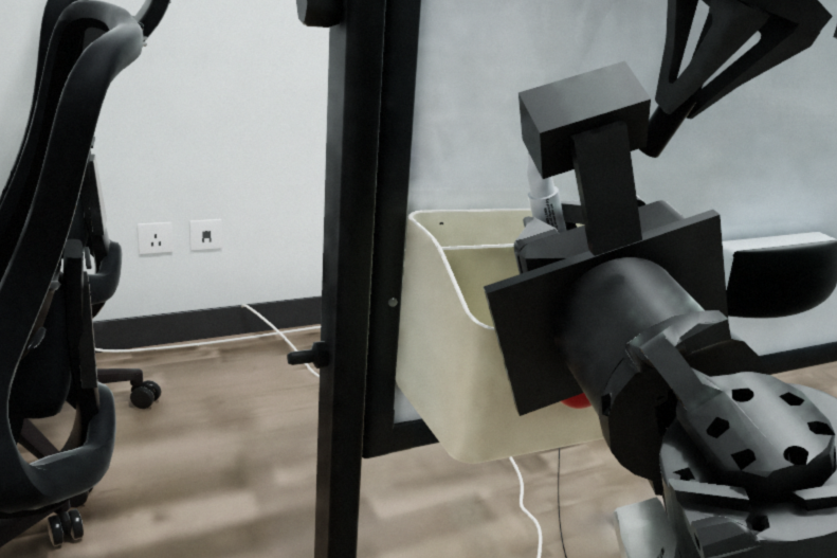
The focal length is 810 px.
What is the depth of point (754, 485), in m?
0.212
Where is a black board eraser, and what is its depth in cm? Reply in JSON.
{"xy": [776, 292], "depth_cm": 58.1}
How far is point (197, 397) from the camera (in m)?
2.050
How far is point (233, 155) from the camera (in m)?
2.204
